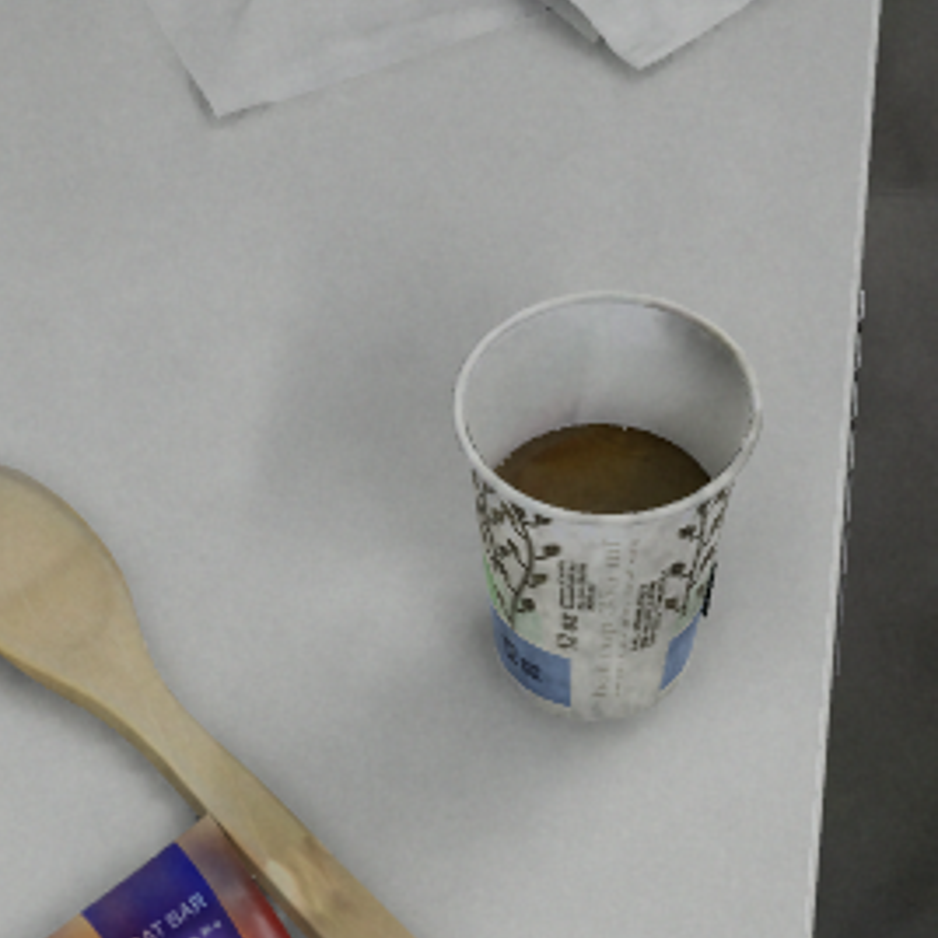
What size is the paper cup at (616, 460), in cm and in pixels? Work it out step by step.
True size ≈ 13.1 cm
Endpoints: (584, 292), (663, 699)
Size in pixels = √((663 − 584)² + (699 − 292)²) = 415 px
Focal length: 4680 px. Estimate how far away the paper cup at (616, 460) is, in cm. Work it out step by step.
Distance from the camera = focal length × true size / size in pixels = 4680 × 13.1 / 415 = 147.7 cm
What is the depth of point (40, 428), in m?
1.529
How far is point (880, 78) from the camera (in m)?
2.758
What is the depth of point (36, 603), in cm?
147.7
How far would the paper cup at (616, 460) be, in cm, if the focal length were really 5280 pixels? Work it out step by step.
Distance from the camera = focal length × true size / size in pixels = 5280 × 13.1 / 415 = 166.7 cm
